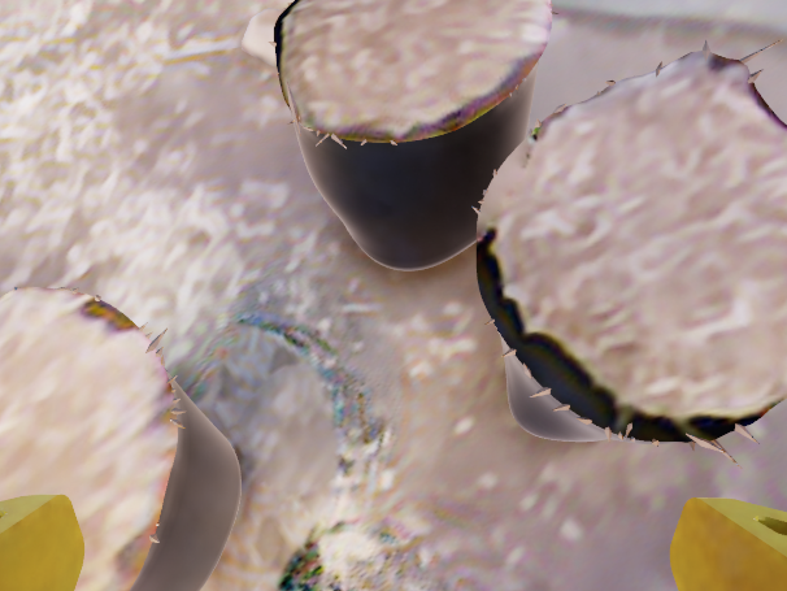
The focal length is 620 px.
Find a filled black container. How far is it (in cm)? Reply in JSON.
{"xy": [604, 305], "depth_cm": 16.3}
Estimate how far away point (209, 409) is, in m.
0.275
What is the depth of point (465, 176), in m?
0.218
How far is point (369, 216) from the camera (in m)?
0.237
